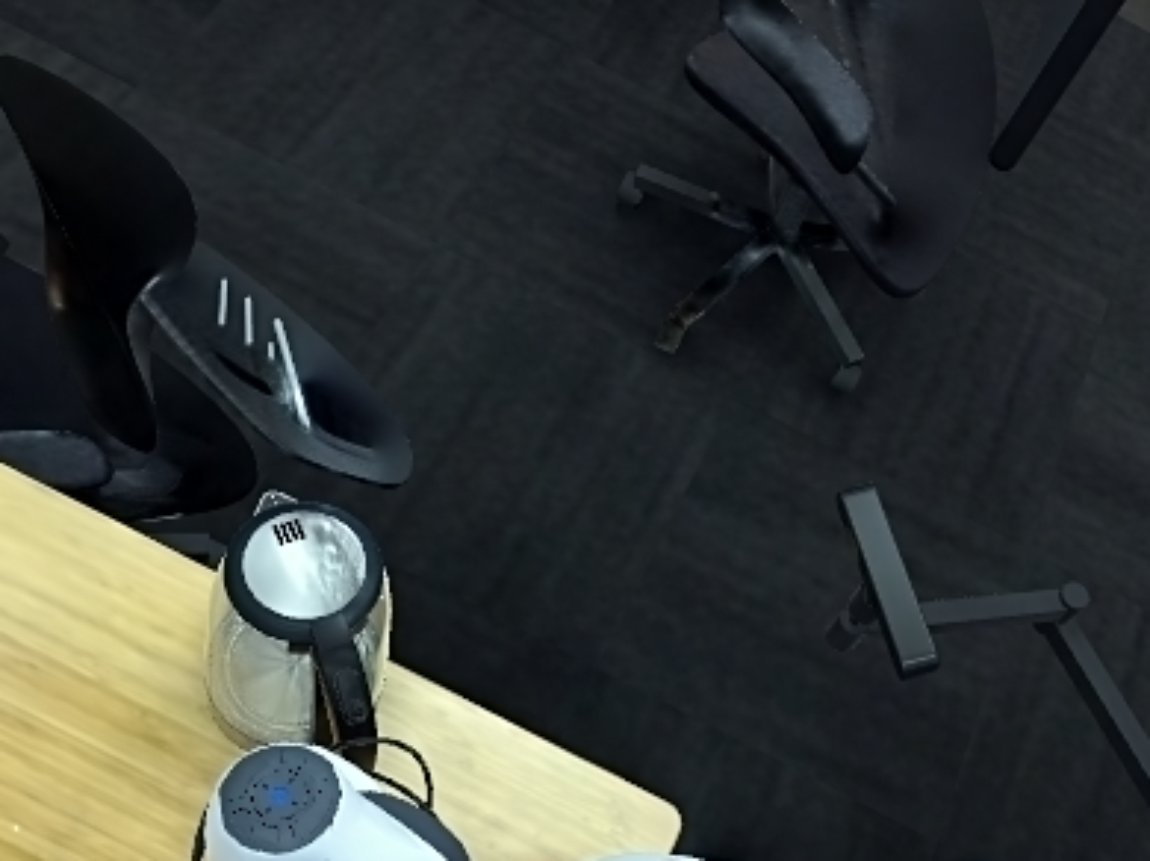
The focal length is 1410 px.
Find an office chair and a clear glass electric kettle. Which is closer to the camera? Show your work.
Office chair: pixel (137, 255), depth ≈ 153.8 cm
Clear glass electric kettle: pixel (316, 570), depth ≈ 108.5 cm
Compare the depths: 108.5 < 153.8
Answer: clear glass electric kettle
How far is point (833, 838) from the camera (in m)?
2.21
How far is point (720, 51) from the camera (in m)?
2.31
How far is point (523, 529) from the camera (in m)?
2.33
